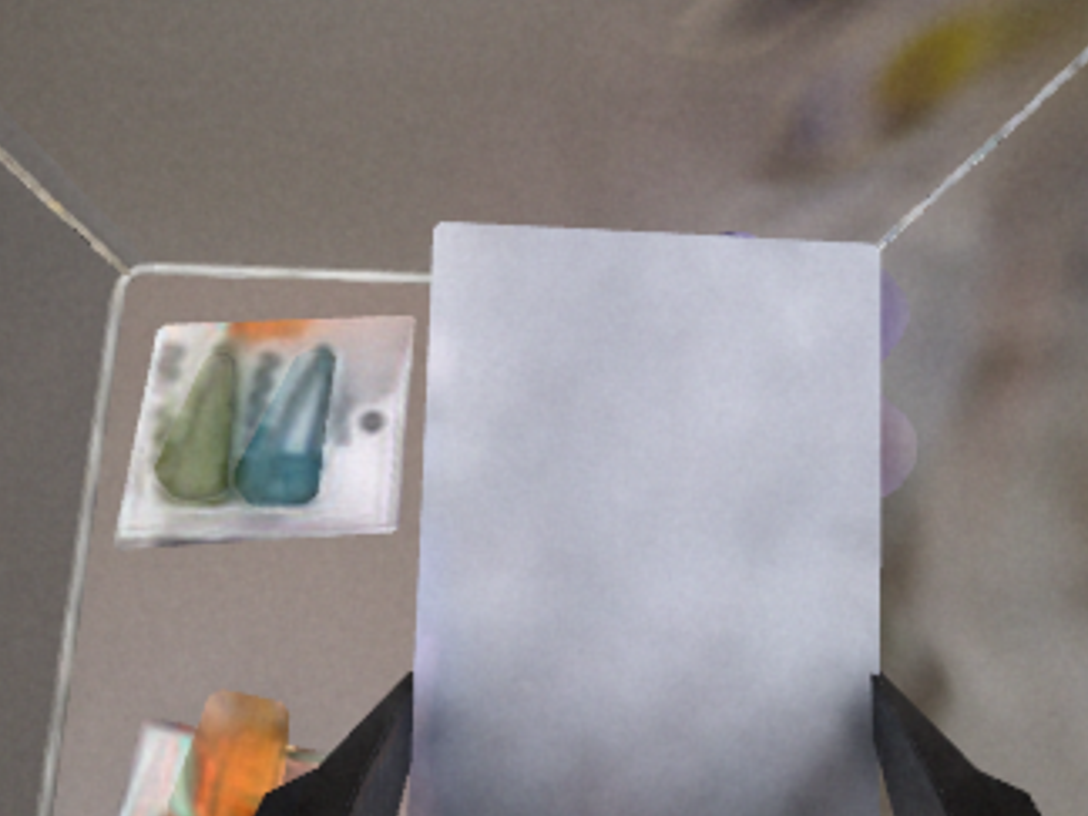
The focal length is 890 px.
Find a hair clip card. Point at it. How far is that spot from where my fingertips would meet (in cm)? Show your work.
Where the fingertips would meet: at (644, 668), depth ≈ 15.1 cm
Hair clip card: at (293, 391), depth ≈ 24.3 cm
Ahead = object depth - fingertip depth = 24.3 - 15.1 = 9.2 cm
Right of the fingertips ≈ -9.5 cm
Down from the fingertips ≈ -4.1 cm
Distance = √(ahead² + right² + down²) = √(9.2² + (-9.5)² + (-4.1)²) = 13.8 cm
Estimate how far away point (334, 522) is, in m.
0.240
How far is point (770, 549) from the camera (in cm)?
14.5
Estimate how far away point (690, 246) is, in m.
0.150
